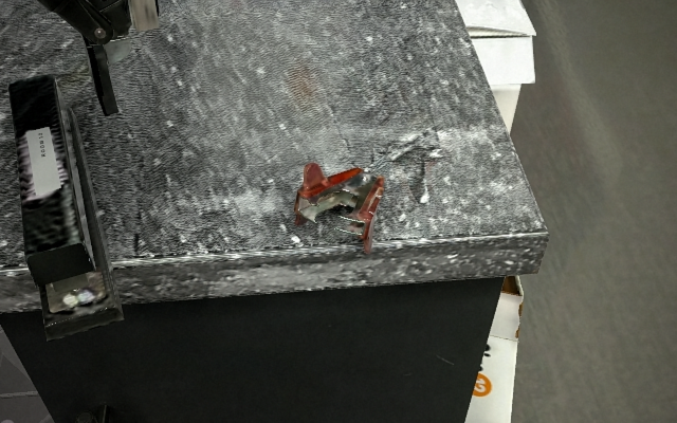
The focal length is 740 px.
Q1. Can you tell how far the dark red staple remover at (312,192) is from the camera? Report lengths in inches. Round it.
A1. I'd say 15 inches.

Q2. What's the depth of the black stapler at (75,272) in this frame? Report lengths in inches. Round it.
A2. 13 inches or so.

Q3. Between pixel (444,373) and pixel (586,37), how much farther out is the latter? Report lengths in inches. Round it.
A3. Pixel (586,37) is farther by 61 inches.

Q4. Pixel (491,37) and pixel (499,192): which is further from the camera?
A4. Pixel (491,37) is more distant.

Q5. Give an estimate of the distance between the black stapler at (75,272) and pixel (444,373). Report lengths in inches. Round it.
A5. approx 12 inches

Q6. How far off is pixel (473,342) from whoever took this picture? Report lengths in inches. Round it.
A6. 20 inches or so.

